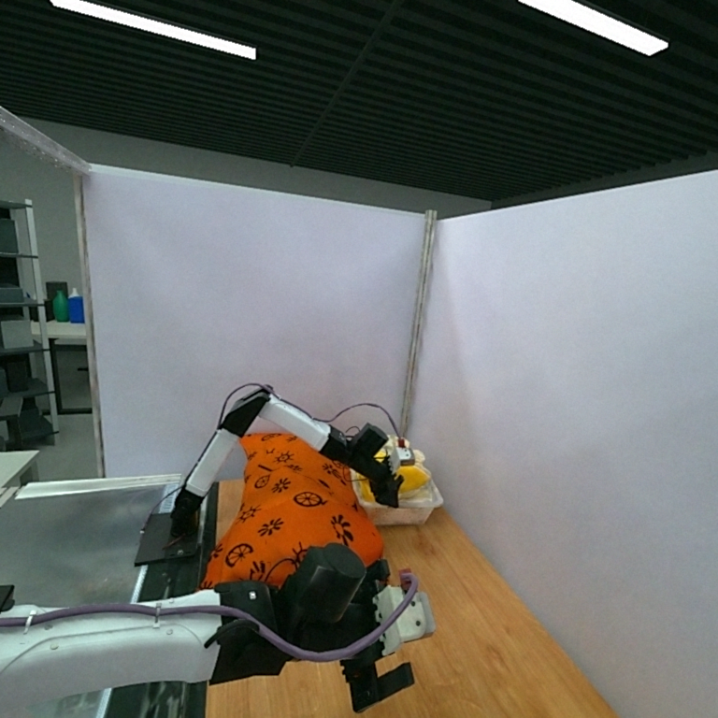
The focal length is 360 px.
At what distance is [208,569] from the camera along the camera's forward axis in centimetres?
79.5

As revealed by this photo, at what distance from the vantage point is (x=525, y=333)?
89.0 cm

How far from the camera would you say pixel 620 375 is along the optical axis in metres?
0.667

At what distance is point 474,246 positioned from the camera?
1.095m

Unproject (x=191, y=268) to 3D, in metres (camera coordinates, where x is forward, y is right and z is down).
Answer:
(1.101, -0.511, -0.275)

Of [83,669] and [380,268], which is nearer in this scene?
[83,669]

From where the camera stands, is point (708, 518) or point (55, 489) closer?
point (708, 518)

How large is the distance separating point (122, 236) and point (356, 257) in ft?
2.299

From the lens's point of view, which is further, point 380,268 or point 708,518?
point 380,268

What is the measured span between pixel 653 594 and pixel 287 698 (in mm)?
654

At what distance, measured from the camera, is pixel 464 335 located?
113.4cm

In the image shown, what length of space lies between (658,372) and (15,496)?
1620 millimetres

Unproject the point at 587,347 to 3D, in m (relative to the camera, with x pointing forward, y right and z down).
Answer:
(0.731, 0.462, -0.024)

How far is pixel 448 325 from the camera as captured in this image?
1.222 m

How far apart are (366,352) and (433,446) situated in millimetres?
416

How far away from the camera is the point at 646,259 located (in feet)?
2.055

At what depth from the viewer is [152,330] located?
3.650 ft
